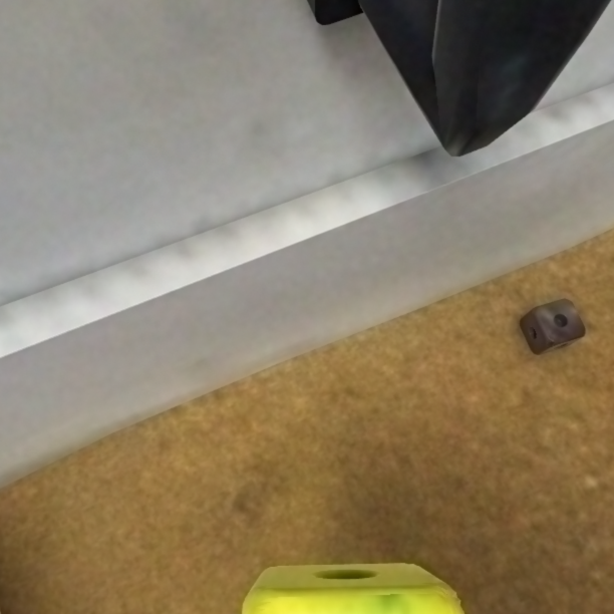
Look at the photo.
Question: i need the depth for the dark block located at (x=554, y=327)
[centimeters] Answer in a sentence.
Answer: From the lens, the dark block located at (x=554, y=327) is about 42.9 centimeters away.

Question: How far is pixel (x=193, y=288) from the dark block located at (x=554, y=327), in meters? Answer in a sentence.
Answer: The segment joining pixel (x=193, y=288) and the dark block located at (x=554, y=327) has a length of 0.328 meters.

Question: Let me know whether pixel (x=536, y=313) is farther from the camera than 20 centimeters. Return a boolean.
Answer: True

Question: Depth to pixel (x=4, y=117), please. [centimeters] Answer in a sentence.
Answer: From where the picture was taken, pixel (x=4, y=117) is about 13.6 centimeters away.

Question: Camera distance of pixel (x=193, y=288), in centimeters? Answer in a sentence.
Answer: The distance from the camera to pixel (x=193, y=288) is 21.6 centimeters.

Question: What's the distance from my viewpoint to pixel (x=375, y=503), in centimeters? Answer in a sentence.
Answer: From the viewpoint of this photo, pixel (x=375, y=503) is 41.5 centimeters away.

